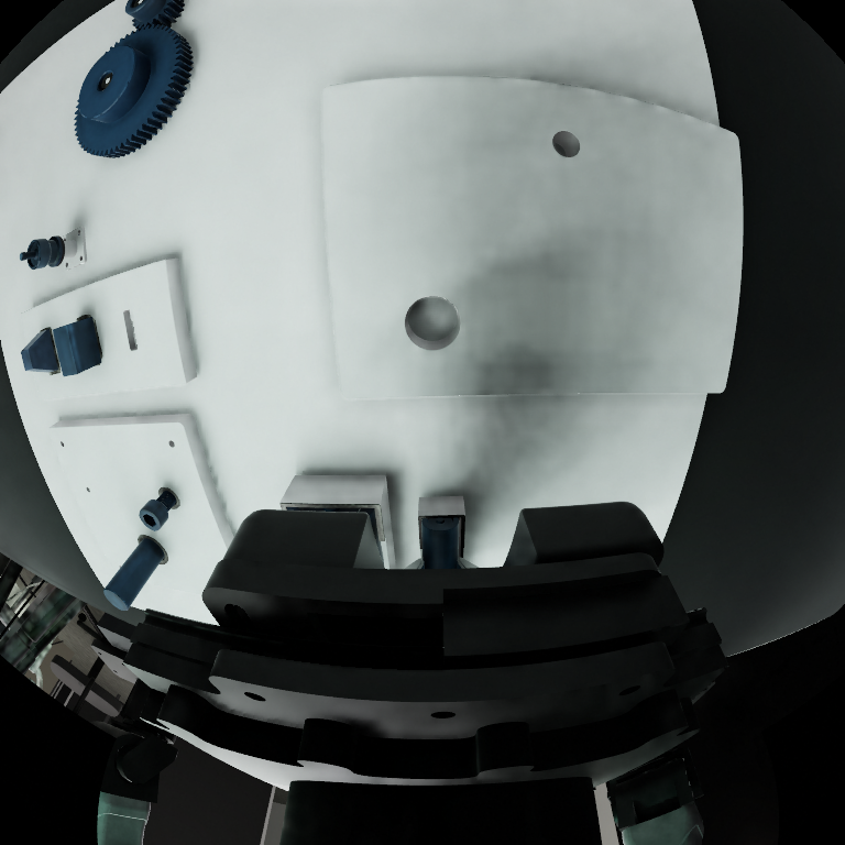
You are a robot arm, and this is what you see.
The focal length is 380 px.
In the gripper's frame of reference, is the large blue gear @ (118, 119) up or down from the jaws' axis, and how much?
The gripper should go 19.6 centimetres up.
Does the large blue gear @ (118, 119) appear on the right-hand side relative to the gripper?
No.
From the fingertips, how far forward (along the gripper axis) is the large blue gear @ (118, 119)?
1.8 centimetres from the fingertips.
